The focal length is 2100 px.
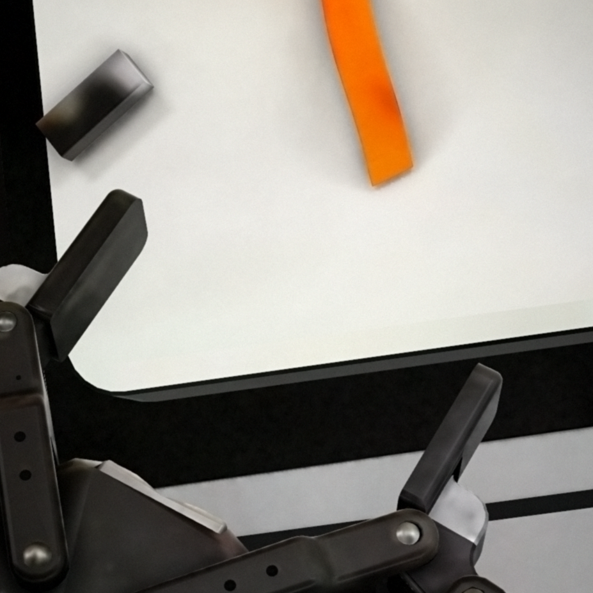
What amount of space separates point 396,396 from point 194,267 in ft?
2.483

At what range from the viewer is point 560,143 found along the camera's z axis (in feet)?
1.847

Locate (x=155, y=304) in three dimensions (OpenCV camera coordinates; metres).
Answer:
(-0.039, 0.002, 0.588)

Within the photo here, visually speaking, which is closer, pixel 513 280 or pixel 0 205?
pixel 513 280

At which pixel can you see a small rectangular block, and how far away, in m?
[84,126], 0.589 m

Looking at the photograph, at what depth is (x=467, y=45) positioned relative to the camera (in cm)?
57.3

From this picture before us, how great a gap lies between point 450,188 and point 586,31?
56mm

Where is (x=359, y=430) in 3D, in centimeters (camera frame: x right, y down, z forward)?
(4.0, 8.6, 133.8)

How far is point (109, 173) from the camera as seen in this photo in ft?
1.955

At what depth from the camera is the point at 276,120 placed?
1.918 ft

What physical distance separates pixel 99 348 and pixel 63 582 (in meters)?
0.167

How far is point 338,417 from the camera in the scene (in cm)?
134.2

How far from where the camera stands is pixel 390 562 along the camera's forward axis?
430 mm

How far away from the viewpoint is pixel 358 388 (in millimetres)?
1341

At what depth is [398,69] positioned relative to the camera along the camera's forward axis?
57.7 cm

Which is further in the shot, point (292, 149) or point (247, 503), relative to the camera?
point (247, 503)

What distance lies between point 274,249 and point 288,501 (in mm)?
172

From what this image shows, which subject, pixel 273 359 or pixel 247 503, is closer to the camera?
pixel 273 359
